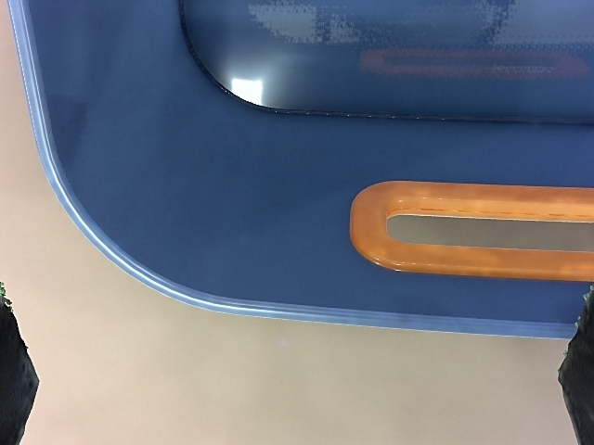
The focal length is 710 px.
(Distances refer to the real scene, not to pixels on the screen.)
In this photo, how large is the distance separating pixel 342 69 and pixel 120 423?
188 millimetres

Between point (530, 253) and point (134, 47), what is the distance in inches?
4.07

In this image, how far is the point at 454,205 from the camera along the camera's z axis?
175 mm

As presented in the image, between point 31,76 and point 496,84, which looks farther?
point 496,84

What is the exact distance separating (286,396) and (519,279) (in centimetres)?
15.8

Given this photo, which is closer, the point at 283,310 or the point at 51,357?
the point at 283,310

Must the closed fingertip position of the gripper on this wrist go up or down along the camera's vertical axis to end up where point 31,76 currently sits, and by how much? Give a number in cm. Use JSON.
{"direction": "up", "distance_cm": 3.3}

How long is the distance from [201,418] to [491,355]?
12.3 cm

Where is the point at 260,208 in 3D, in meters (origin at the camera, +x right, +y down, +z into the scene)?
(-0.009, -0.004, 0.174)

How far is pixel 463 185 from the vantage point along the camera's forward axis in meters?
0.18

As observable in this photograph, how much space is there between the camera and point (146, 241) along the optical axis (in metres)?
0.15

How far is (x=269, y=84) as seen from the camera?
8.32 inches

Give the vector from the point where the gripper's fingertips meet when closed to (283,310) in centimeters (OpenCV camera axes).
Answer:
(-0.3, 1.0, 2.4)

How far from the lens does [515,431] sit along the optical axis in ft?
0.95

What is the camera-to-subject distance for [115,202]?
0.488 ft

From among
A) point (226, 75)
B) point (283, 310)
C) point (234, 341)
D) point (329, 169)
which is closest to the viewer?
point (283, 310)

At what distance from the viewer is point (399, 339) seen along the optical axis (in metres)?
0.27

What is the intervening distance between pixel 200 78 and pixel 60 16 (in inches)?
3.08

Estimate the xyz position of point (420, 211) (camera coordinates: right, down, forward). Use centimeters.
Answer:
(3.1, -0.3, 17.7)

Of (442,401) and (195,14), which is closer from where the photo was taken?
(195,14)

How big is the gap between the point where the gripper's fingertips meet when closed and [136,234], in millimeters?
44

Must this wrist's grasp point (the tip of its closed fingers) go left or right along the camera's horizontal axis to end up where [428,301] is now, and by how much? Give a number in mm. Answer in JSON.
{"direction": "right", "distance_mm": 27}

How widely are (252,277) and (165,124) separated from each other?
0.05m

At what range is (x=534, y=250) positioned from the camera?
15.9 centimetres

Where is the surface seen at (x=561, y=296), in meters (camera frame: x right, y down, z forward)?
(0.056, 0.016, 0.149)

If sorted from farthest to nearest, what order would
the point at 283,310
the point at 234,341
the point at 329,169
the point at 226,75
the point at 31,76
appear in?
the point at 234,341 > the point at 226,75 > the point at 329,169 > the point at 283,310 > the point at 31,76

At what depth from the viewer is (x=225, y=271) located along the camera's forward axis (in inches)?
6.05
